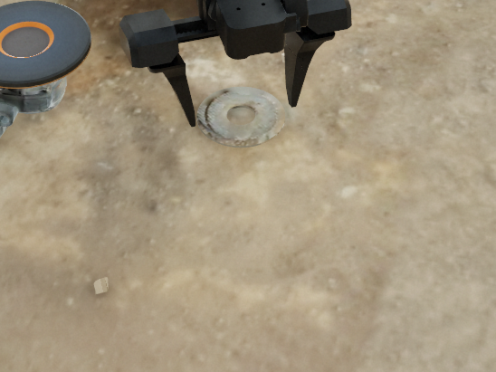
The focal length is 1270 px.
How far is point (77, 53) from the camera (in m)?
1.020
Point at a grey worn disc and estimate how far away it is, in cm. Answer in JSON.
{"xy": [274, 117], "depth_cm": 109.9}
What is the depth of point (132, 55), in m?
1.020
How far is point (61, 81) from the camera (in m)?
1.059
